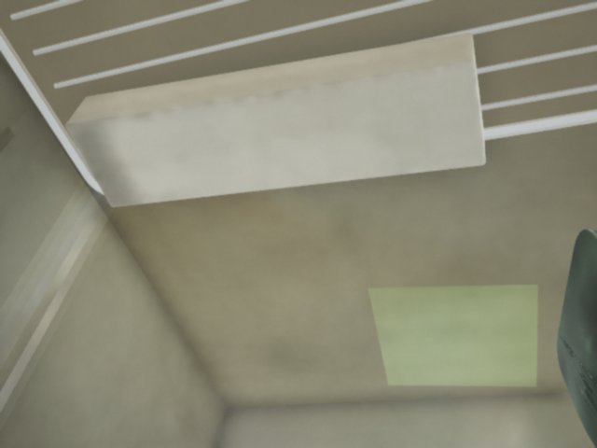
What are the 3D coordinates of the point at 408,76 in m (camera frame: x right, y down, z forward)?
(0.023, -0.031, 0.142)

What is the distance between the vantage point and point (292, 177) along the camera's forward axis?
0.540 ft

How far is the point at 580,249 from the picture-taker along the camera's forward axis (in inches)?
3.51

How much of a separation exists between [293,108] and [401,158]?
27 millimetres

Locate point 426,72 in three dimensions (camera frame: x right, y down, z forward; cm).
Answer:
(2.6, -3.1, 14.0)

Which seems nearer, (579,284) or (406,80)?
(579,284)

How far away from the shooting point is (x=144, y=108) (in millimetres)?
161

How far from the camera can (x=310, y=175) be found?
16.3cm

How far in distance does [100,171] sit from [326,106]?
6.2 cm

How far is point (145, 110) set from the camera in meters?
0.160

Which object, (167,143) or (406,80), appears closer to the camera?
(406,80)

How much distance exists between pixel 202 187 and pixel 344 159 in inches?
1.47

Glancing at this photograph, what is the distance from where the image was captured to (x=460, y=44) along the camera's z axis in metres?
0.143

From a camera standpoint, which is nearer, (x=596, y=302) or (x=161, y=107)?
(x=596, y=302)

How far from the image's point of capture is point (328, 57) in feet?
0.509

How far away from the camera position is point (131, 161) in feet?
0.556
